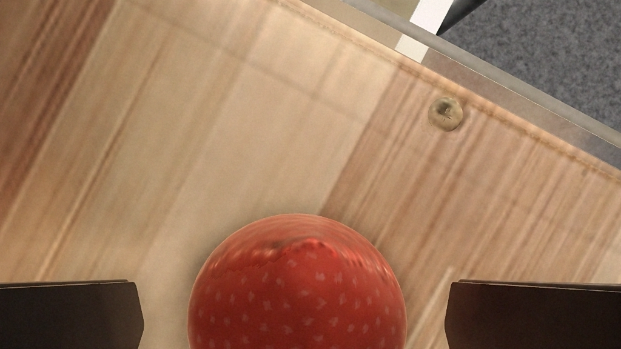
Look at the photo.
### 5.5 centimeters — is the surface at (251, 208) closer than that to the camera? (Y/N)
N

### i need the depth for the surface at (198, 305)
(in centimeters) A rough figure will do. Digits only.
10

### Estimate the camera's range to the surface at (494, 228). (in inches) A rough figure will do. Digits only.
5

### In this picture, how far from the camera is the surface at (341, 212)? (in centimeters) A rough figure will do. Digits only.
13

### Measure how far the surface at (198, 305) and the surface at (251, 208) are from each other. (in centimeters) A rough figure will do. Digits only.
3

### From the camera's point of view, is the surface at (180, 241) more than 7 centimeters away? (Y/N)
Y

